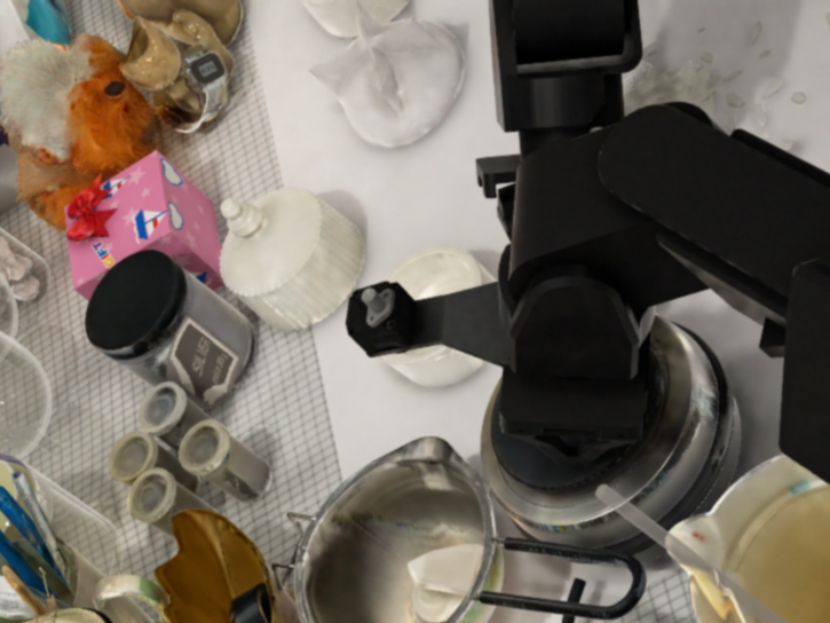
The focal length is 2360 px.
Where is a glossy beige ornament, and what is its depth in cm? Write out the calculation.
Location: (150, 50)
Edge pixels: (144, 89), (179, 54)
Size in the image = √((179 − 144)² + (89 − 54)²) = 49 px
Actual size ≈ 3.3 cm
Distance from the camera = focal length × actual size / size in the image = 2360 × 3.3 / 49 = 158.9 cm
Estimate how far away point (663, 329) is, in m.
1.20
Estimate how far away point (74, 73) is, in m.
1.53
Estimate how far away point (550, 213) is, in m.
1.00
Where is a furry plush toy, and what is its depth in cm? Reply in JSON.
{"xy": [52, 86], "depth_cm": 154.1}
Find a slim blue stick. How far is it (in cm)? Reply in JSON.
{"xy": [28, 574], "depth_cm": 136.3}
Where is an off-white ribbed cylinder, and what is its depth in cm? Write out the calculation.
Location: (300, 261)
Edge pixels: (221, 205), (344, 299)
Size in the image = √((344 − 221)² + (299 − 205)²) = 155 px
Actual size ≈ 9.7 cm
Distance from the camera = focal length × actual size / size in the image = 2360 × 9.7 / 155 = 147.7 cm
